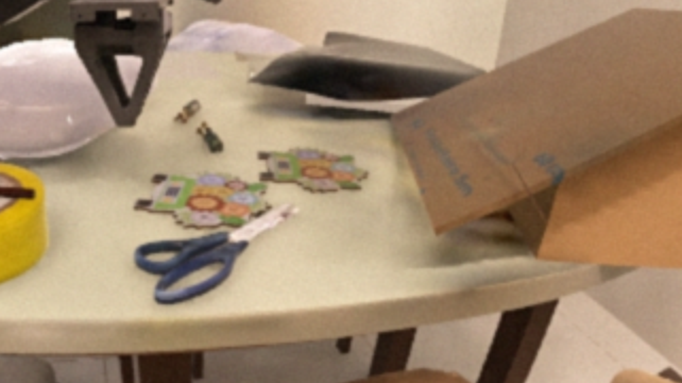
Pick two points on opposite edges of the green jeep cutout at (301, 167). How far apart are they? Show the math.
Actual span: about 9.8 cm
Opposite edges: (266, 161), (361, 179)
Apparent span = sqrt((361 - 266)^2 + (179 - 161)^2) = 97 px
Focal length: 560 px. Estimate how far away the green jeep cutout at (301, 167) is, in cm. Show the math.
Distance from the camera = focal length * actual span / apparent span = 560 * 9.8 / 97 = 56.6 cm
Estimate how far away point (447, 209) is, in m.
0.401
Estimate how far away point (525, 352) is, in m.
0.850
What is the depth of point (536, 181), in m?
0.371
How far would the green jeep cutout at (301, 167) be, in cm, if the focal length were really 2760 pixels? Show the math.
Distance from the camera = focal length * actual span / apparent span = 2760 * 9.8 / 97 = 278.8 cm
